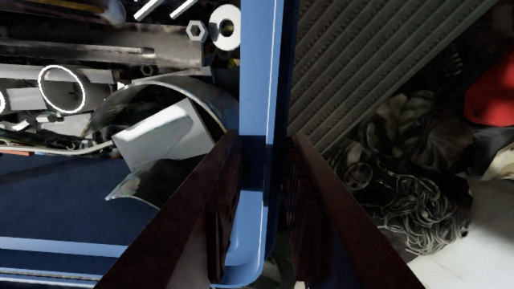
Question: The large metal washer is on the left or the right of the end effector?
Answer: Left

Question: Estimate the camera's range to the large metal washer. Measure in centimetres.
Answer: 10.2 centimetres

